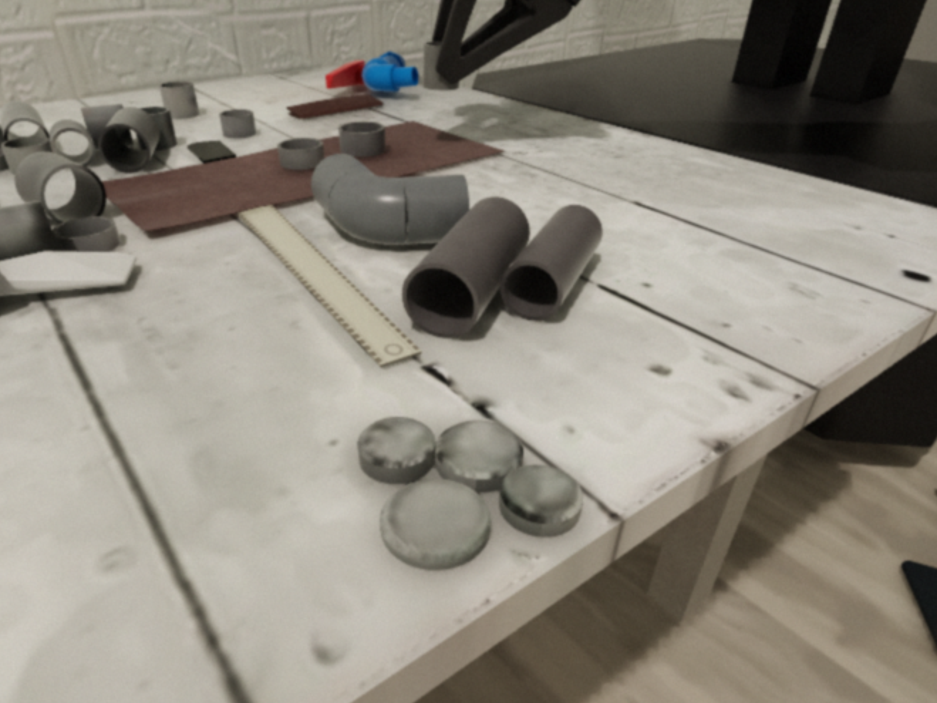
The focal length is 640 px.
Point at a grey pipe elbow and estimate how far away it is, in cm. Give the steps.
Position in the image: (442, 205)
Edge pixels: (381, 243), (393, 177)
Span in the image = sqrt((393 - 381)^2 + (243 - 177)^2) = 67 px
Real span: about 2.9 cm
Distance from the camera = focal length * real span / span in the image = 640 * 2.9 / 67 = 27.7 cm
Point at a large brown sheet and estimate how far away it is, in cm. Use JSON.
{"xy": [250, 174], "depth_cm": 38.2}
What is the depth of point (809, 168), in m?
0.500
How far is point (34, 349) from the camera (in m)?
0.229
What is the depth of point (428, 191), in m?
0.280
